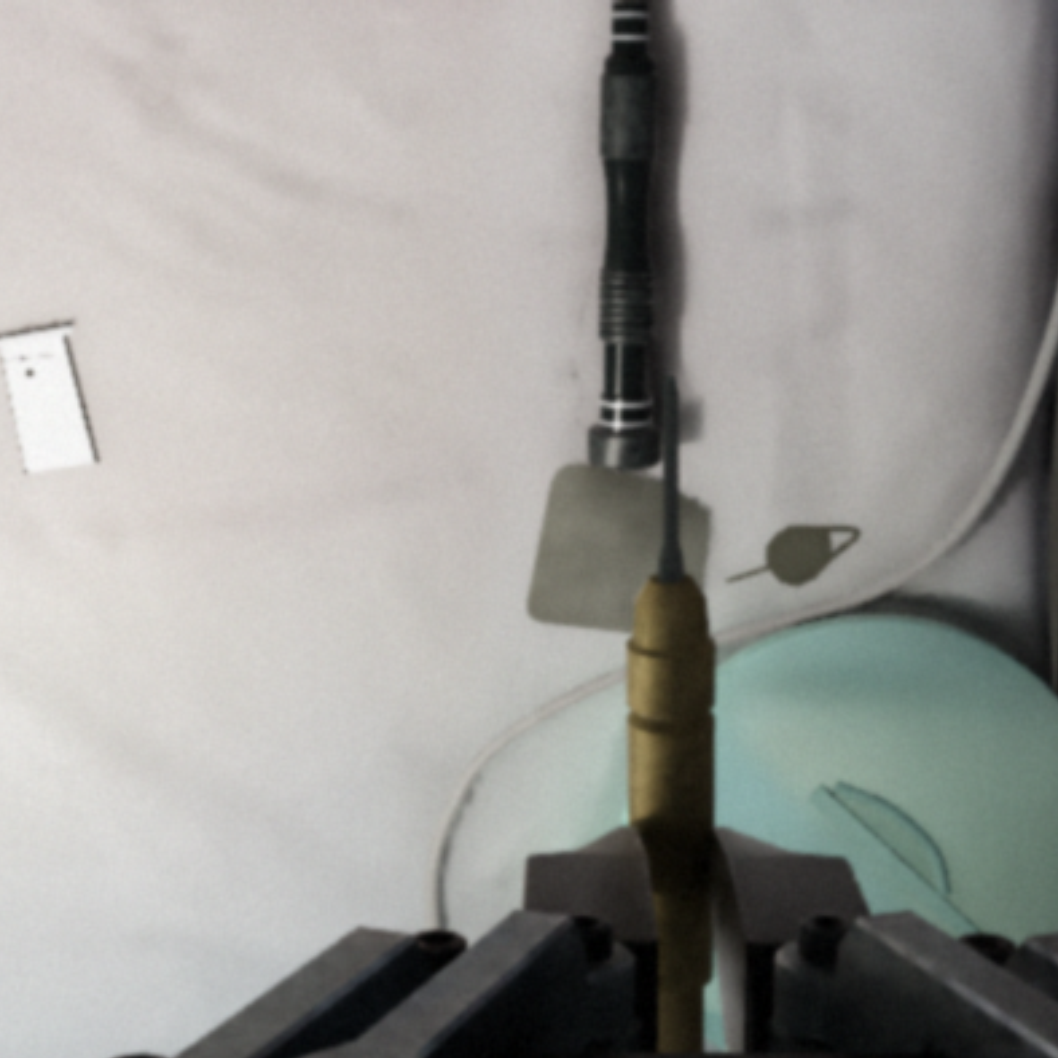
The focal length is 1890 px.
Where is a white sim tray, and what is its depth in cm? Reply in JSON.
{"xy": [46, 398], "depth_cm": 43.4}
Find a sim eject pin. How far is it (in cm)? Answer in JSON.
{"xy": [806, 559], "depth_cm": 44.4}
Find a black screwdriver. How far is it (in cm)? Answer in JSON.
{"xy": [643, 441], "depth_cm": 42.0}
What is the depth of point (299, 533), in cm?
44.5
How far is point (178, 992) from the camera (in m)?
0.49
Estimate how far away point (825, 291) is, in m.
0.42
